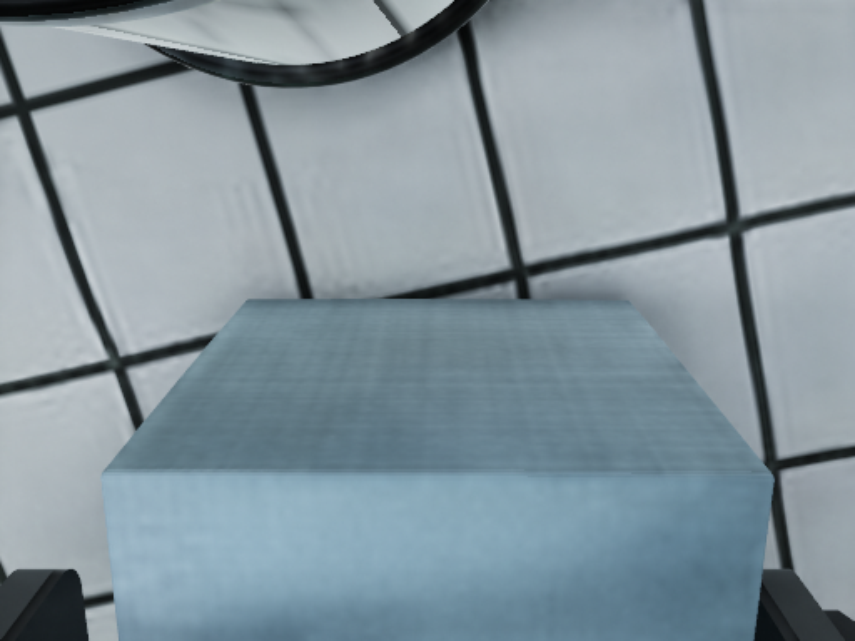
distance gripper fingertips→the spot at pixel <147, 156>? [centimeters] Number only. 8.7
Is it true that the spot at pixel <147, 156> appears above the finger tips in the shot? yep
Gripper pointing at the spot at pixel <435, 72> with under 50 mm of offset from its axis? nope
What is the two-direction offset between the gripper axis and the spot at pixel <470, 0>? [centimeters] 1.0 right, 8.2 up
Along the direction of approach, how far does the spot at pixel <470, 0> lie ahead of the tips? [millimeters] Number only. 40
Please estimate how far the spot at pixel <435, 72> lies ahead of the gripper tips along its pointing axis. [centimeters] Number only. 4.6
